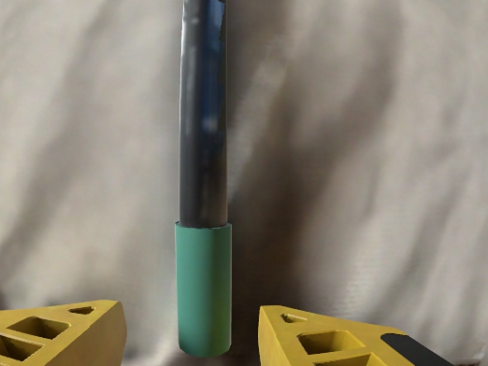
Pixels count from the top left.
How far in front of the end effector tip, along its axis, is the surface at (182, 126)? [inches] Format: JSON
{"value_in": 0.7}
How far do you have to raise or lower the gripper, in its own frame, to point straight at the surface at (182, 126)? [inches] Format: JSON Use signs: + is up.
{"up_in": 2.0}
